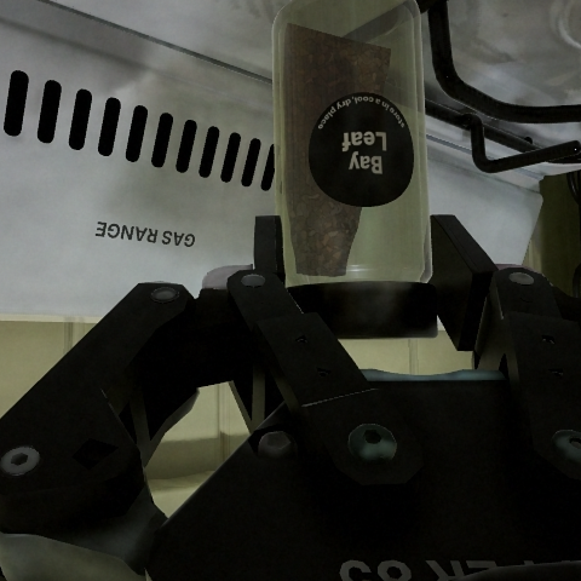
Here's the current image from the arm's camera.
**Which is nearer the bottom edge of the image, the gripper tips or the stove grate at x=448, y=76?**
the gripper tips

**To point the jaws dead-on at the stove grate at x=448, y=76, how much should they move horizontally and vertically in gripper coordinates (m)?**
right: 0.038, up: 0.038

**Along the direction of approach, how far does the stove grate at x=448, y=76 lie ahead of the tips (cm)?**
5.3

